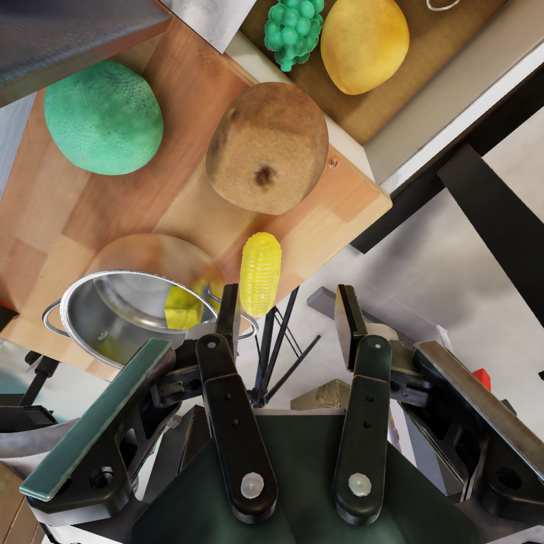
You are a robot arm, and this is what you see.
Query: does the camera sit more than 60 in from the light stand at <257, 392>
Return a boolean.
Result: false
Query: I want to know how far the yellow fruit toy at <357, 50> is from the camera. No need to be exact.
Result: 10 in
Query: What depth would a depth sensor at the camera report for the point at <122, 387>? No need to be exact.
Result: 5 in
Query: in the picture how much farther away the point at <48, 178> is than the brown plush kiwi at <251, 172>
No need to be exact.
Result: 3 in
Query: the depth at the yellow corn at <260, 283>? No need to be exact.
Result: 12 in
